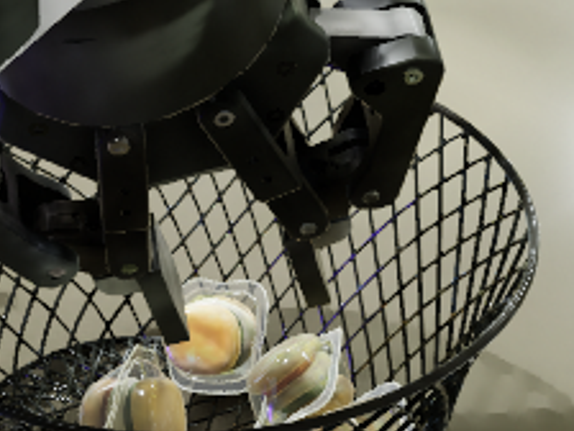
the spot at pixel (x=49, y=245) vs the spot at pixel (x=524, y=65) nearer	spot at pixel (x=49, y=245)
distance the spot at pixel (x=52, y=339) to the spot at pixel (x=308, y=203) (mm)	173
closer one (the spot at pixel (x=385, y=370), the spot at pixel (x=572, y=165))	spot at pixel (x=385, y=370)
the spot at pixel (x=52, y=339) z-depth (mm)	632
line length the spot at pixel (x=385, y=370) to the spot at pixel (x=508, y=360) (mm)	42
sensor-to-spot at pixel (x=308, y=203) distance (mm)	488
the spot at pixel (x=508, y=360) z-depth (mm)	627
